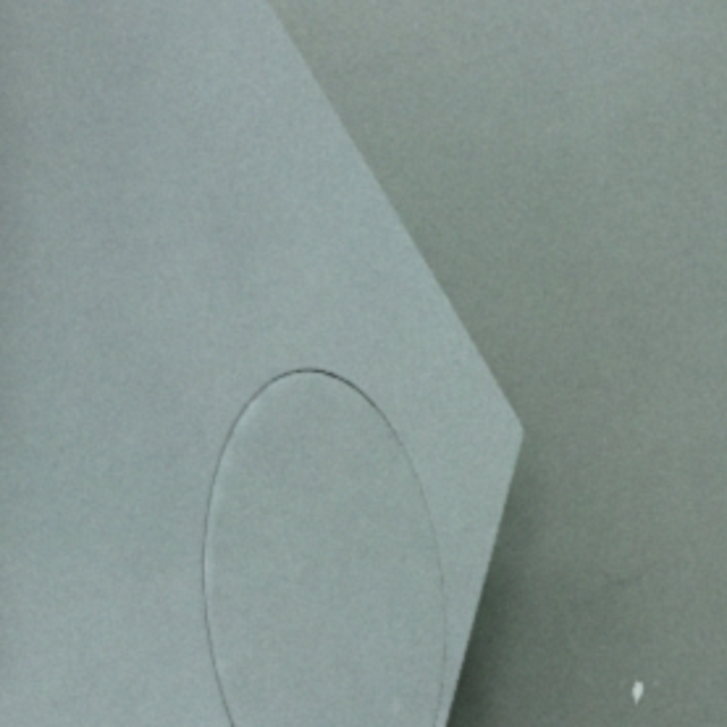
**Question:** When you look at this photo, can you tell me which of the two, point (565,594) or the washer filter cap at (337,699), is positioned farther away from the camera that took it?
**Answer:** point (565,594)

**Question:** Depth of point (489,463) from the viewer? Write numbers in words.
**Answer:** five hundred eighty-eight millimetres

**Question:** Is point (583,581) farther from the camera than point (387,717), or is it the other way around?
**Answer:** point (583,581)

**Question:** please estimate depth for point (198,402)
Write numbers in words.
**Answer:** four hundred sixty-eight millimetres

